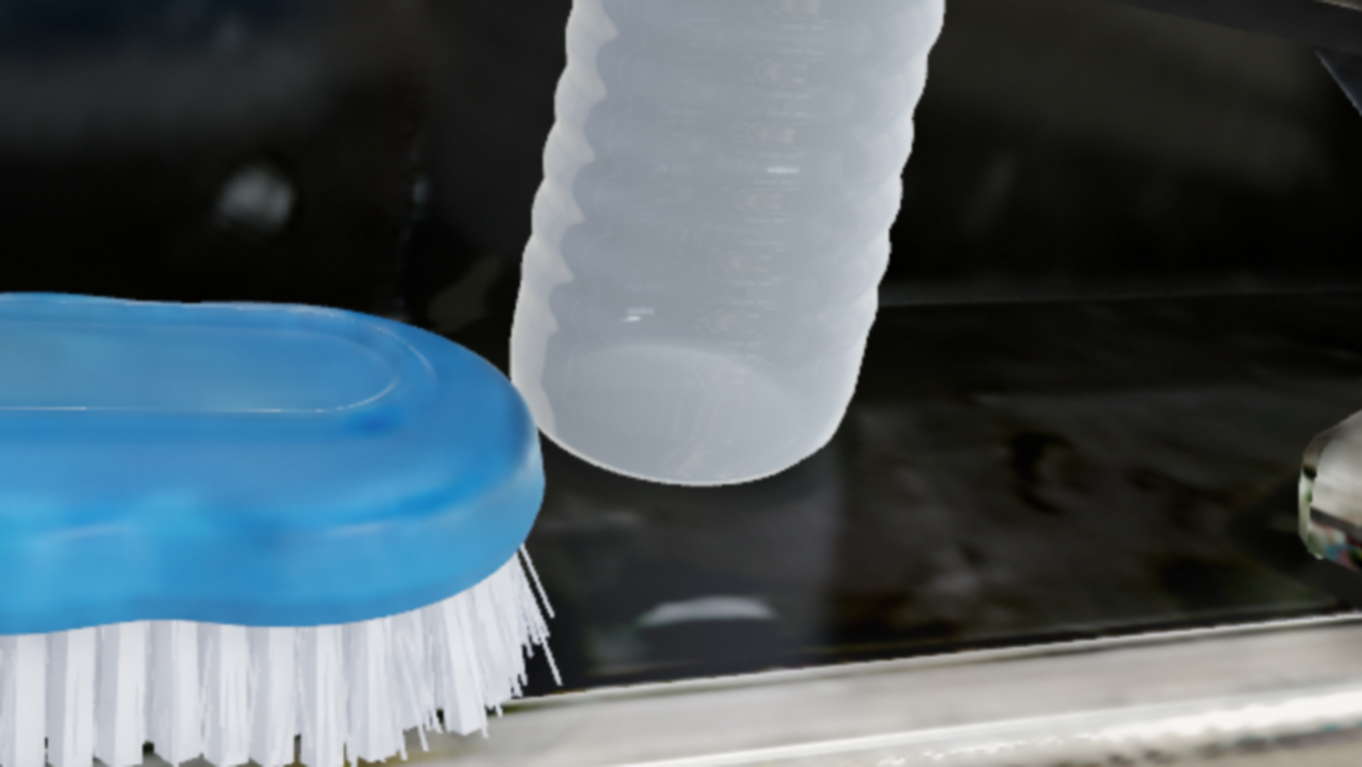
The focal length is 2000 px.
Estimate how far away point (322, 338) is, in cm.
27.7
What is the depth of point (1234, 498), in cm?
36.0
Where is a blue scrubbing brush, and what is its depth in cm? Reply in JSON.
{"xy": [132, 471], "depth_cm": 24.2}
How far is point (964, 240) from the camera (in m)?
0.414
